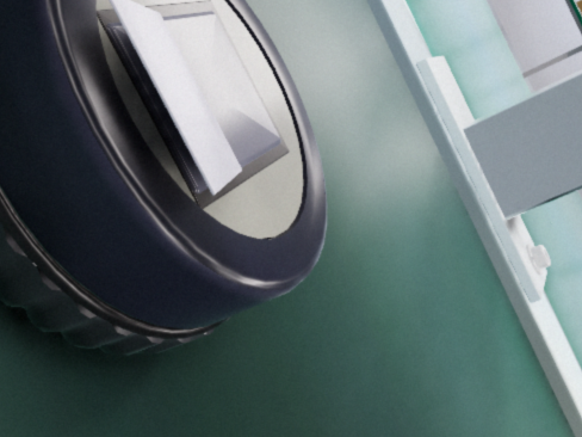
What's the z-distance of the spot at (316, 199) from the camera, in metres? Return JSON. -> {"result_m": 0.109}
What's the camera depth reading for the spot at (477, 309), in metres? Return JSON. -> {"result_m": 0.245}
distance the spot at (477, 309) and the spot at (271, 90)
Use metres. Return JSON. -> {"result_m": 0.154}
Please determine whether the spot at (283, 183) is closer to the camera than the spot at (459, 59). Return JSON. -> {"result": true}
